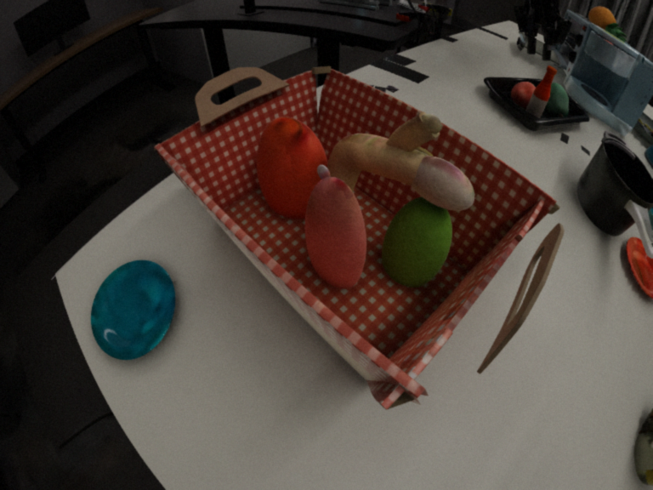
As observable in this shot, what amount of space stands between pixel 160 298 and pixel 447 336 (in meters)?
0.232

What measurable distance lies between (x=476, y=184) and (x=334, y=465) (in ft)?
0.774

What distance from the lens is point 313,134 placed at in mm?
230

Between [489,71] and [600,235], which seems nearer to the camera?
[600,235]

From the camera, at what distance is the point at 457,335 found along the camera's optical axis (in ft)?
0.732

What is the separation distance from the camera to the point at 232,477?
16.4 centimetres

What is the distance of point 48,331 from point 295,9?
66.21 inches

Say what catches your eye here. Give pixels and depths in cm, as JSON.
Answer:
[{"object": "toy lime", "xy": [426, 245], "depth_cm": 19.2}, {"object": "blue plate", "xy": [130, 299], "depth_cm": 23.6}, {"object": "beige curved toy", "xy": [451, 189], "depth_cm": 15.7}, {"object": "pinkish-red toy fruit", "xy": [337, 259], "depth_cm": 19.7}, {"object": "black container", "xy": [628, 193], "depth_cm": 21.8}]

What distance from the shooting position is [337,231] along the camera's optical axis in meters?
0.175

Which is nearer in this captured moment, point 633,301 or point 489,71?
point 633,301

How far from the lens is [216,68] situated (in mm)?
1264

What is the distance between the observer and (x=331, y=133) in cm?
30.0

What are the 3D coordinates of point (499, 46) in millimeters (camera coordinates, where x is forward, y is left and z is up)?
(657, -523, 600)

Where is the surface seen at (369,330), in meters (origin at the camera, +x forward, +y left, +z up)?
(0.219, -0.033, -0.065)

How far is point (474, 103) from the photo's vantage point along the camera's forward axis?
42.7cm

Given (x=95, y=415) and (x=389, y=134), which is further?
(x=95, y=415)

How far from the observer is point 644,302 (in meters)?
0.220

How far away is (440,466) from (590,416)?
0.162 meters
